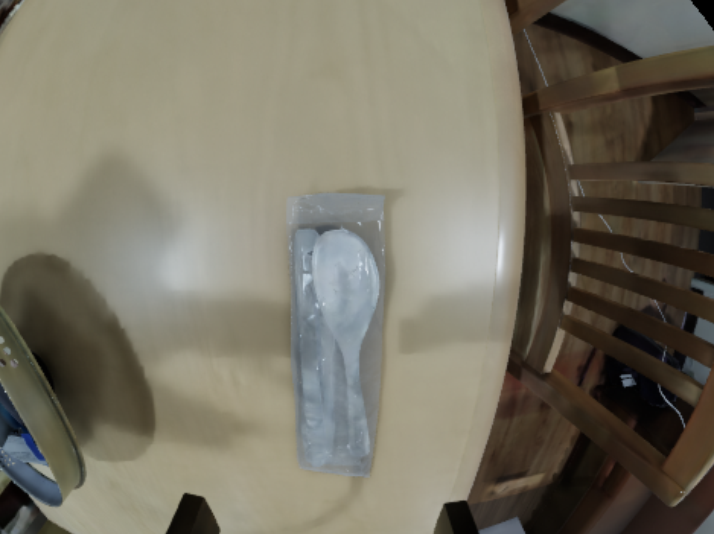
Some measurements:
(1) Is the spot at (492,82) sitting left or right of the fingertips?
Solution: right
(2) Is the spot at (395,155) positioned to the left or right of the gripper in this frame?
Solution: right
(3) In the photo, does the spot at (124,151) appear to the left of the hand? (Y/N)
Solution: Y.
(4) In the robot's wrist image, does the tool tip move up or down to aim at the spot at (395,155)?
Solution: up
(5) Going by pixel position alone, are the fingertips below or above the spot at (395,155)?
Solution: Below.
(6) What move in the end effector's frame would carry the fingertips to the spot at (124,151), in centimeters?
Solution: left by 12.9, then up by 13.4, then forward by 9.9
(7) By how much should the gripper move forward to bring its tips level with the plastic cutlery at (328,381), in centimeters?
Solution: 8.8
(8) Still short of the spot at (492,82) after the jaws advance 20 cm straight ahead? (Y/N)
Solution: N.
